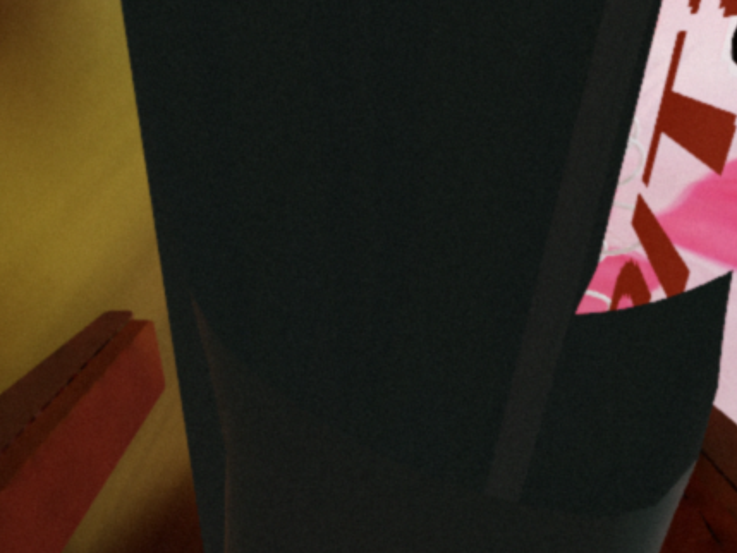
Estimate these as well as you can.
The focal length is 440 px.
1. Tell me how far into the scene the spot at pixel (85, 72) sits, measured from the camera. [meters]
0.087 m
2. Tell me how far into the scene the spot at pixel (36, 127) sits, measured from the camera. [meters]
0.079 m
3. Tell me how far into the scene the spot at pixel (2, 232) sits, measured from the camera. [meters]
0.076 m
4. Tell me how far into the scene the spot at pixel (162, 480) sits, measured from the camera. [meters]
0.125 m
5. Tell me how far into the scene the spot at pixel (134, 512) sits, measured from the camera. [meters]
0.116 m
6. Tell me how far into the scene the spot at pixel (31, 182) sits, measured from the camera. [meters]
0.080 m
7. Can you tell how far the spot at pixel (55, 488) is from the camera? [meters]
0.042 m
